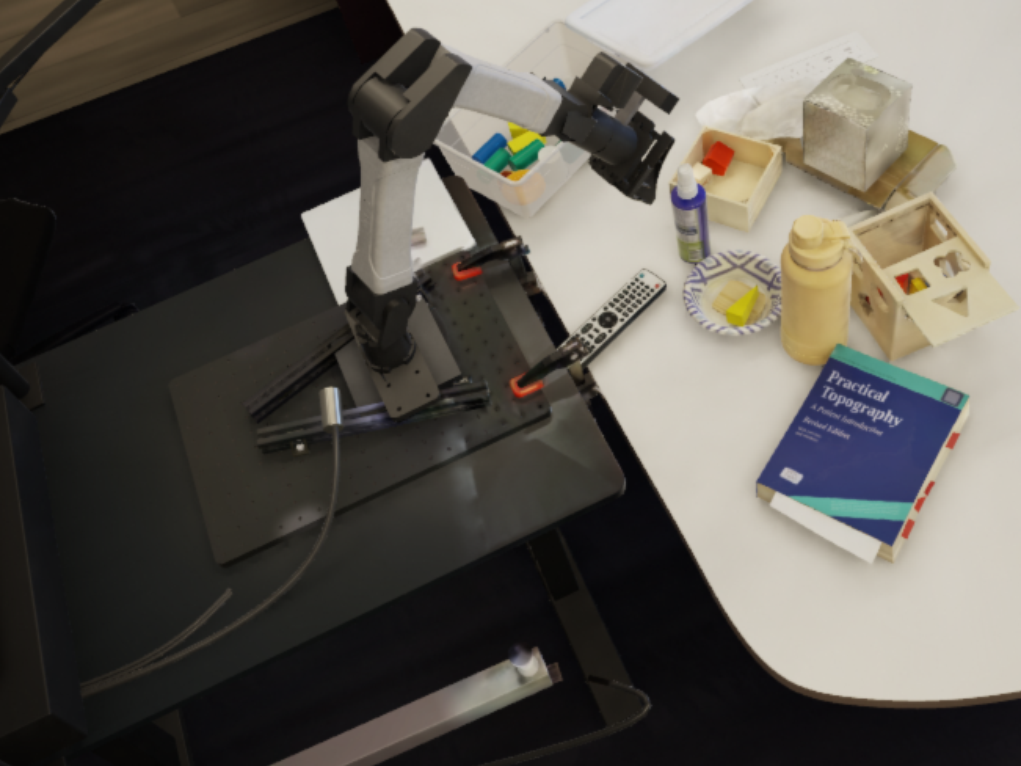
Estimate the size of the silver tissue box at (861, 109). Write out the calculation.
Physical size ≈ 17.1 cm
Edge pixels: (832, 177), (879, 69)
Apparent size = √((879 − 832)² + (177 − 69)²) = 118 px
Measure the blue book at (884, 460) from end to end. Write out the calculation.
Physical size ≈ 19.1 cm
Edge pixels: (797, 413), (932, 486)
Apparent size = √((932 − 797)² + (486 − 413)²) = 153 px
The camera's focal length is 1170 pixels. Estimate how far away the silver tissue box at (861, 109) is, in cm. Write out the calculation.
Distance from the camera = focal length × physical size ÷ apparent size = 1170 × 17.1 ÷ 118 = 169.6 cm
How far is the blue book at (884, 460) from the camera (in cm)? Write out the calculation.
Distance from the camera = focal length × physical size ÷ apparent size = 1170 × 19.1 ÷ 153 = 146.1 cm
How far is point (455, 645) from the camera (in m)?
2.263
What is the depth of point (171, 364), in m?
1.649
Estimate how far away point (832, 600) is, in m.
1.436
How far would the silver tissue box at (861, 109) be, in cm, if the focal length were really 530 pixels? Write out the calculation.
Distance from the camera = focal length × physical size ÷ apparent size = 530 × 17.1 ÷ 118 = 76.8 cm
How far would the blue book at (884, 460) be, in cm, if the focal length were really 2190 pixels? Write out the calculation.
Distance from the camera = focal length × physical size ÷ apparent size = 2190 × 19.1 ÷ 153 = 273.4 cm
